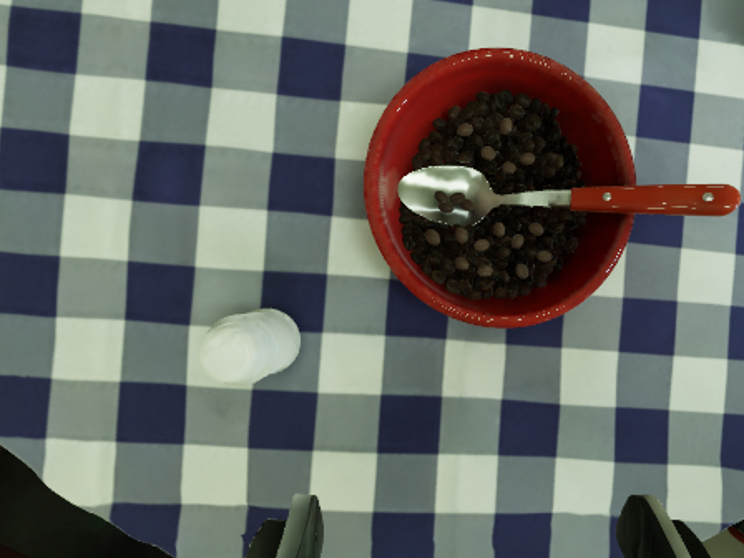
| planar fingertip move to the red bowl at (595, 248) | Right: 9.5 cm and up: 1.6 cm |
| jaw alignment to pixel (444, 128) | Left: 0.0 cm and up: 8.1 cm |
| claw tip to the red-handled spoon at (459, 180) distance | 19.7 cm |
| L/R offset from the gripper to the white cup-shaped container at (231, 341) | Left: 11.2 cm |
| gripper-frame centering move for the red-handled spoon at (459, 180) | Right: 1.0 cm and up: 5.0 cm |
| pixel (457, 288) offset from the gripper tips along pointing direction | 14.2 cm |
